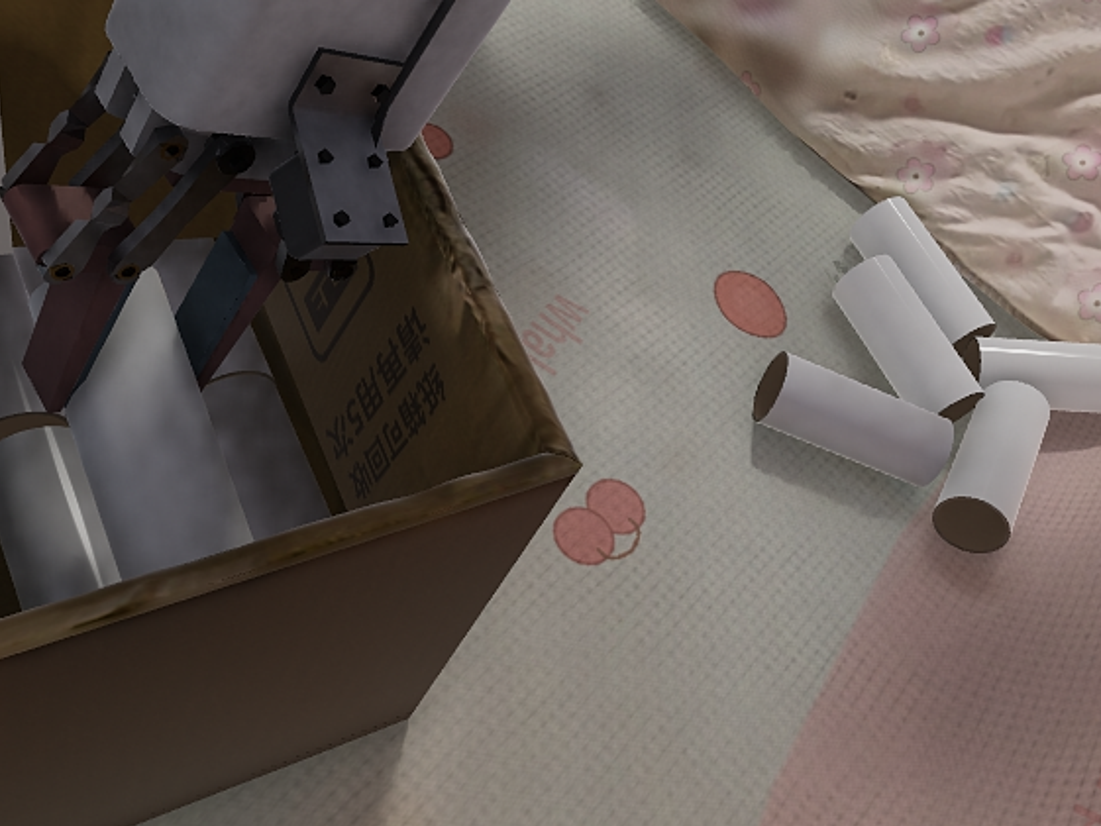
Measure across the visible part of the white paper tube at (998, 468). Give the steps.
True span ~ 3.9 cm
Endpoints: (957, 452), (1028, 480)
Span in pixels = sqrt((1028 - 957)**2 + (480 - 452)**2) = 76 px
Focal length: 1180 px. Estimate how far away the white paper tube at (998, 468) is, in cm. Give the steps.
Depth = focal length * true span / span in pixels = 1180 * 3.9 / 76 = 60.6 cm
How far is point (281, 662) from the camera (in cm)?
35.0
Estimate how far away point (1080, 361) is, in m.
0.686
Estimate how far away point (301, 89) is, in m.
0.287
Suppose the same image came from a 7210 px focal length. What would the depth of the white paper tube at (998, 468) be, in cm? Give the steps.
Depth = focal length * true span / span in pixels = 7210 * 3.9 / 76 = 370.0 cm
